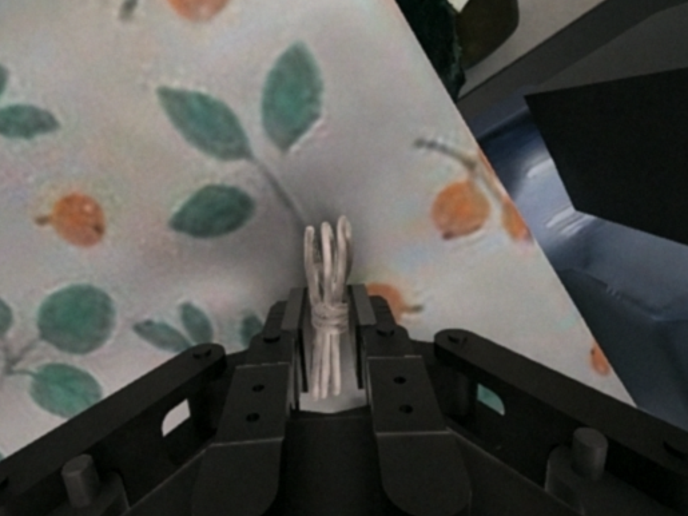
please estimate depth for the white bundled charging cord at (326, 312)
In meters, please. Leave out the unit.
0.153

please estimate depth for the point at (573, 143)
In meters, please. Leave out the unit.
0.391

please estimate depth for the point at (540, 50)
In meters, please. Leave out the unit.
0.665

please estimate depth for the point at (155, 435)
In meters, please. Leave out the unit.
0.089

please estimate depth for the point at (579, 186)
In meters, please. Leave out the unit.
0.427

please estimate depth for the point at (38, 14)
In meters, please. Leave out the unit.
0.135

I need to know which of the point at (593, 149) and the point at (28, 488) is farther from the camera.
point at (593, 149)

